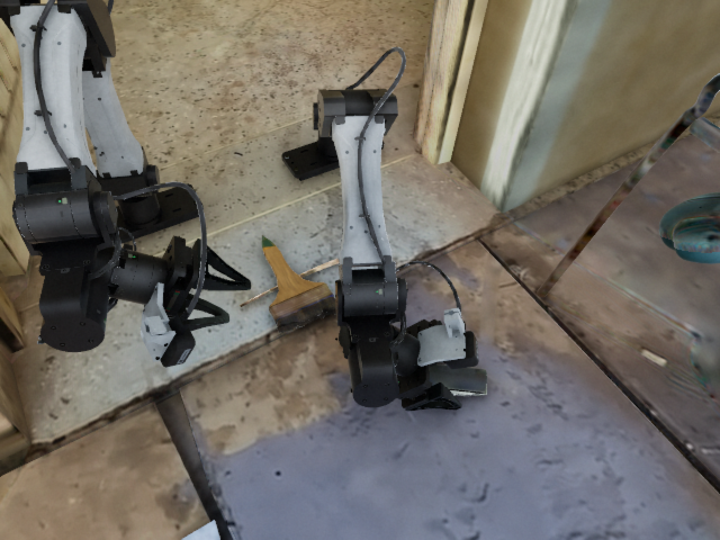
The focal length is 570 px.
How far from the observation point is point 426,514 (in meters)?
0.76

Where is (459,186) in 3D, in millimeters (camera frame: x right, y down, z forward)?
(195, -164, 1123)

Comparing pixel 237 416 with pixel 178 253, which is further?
pixel 237 416

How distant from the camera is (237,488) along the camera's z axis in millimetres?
760

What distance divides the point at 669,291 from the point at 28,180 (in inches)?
38.69

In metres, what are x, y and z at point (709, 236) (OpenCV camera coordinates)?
(0.454, -0.043, 0.747)

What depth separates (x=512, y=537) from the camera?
74.6 centimetres

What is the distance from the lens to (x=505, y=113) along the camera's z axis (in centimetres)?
97.0

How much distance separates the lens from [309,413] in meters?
0.83

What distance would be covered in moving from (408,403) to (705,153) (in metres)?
0.93

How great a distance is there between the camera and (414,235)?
3.407 feet

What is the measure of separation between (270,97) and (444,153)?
407 mm

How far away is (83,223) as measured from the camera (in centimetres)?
55.7

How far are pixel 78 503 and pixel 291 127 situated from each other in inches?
30.82

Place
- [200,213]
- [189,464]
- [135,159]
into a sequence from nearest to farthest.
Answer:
[200,213]
[189,464]
[135,159]

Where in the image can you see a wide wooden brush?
[293, 295]

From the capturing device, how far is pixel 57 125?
566mm

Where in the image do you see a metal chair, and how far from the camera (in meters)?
[699, 127], 0.697 meters

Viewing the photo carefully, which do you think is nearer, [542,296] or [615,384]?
[615,384]
